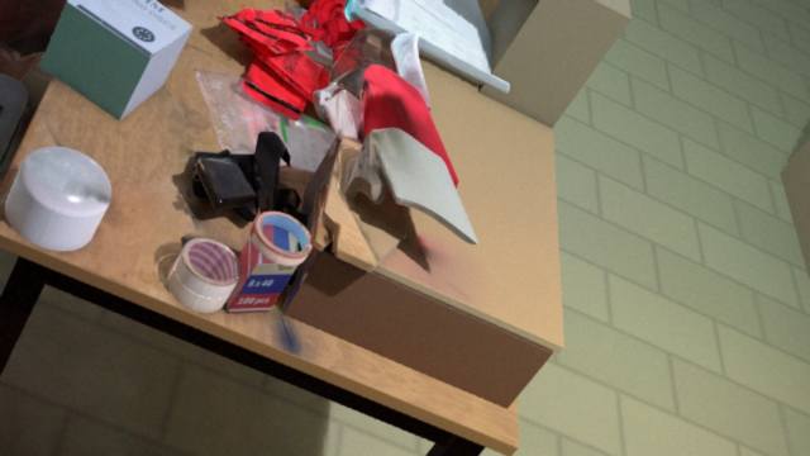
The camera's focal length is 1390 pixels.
Q1. Check whether the width of the white tape roll near (204, 288) is under 13 centimeters. (Y/N)
A1. Y

Q2. distance camera the white cylinder
A2. ~190 centimeters

Q3. For my lab report, what is the width of the white cylinder?
A3. ~13 centimeters

